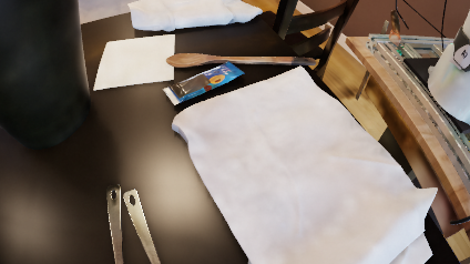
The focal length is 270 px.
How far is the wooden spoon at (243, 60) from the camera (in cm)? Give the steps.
Physical size ≈ 30.0 cm
Endpoints: (166, 60), (314, 60)
Size in pixels = 314 - 166 = 148 px
Distance from the camera = focal length · physical size / size in pixels = 270 · 30.0 / 148 = 54.7 cm
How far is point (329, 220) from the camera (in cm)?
28.6
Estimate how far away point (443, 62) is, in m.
0.40
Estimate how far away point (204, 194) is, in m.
0.32
